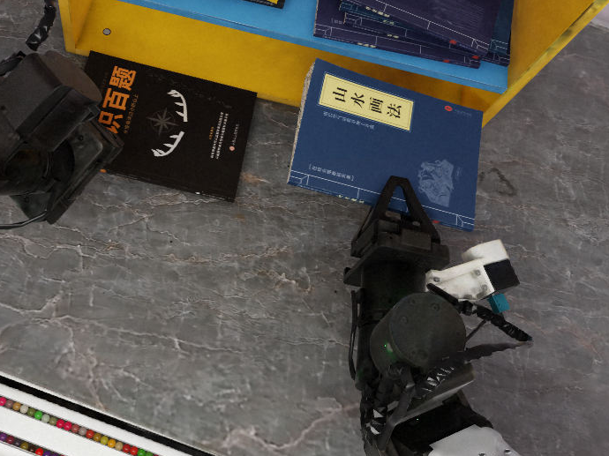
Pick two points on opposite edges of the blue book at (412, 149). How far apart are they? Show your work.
Actual size: about 18.7 cm
Opposite edges: (297, 119), (478, 167)
Apparent size = sqrt((478 - 297)^2 + (167 - 119)^2) = 187 px
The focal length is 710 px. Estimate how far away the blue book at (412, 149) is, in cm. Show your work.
Depth = focal length * actual size / apparent size = 710 * 18.7 / 187 = 71.0 cm
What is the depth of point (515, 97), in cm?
94.1
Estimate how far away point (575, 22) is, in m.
0.65
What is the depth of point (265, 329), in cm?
76.8
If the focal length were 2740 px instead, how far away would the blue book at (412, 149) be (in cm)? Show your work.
Depth = focal length * actual size / apparent size = 2740 * 18.7 / 187 = 274.0 cm
